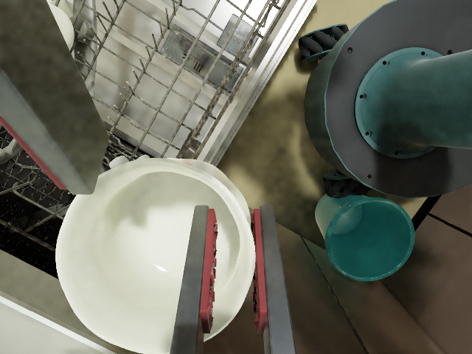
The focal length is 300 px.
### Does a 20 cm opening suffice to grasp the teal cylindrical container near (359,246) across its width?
nope

